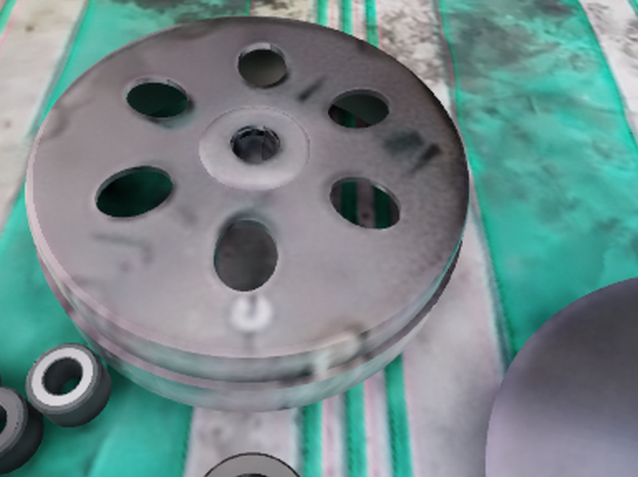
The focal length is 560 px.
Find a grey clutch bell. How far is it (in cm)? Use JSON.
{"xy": [320, 332], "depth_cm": 13.6}
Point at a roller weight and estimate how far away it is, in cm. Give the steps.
Position in the image: (55, 373)
Opposite edges: (40, 356), (99, 414)
Size in the image = √((99 - 40)² + (414 - 356)²) = 83 px
Real size ≈ 2.3 cm
Distance from the camera = focal length · real size / size in the image = 560 · 2.3 / 83 = 15.5 cm
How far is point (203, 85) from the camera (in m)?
0.18
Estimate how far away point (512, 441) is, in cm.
13.8
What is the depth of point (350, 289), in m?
0.14
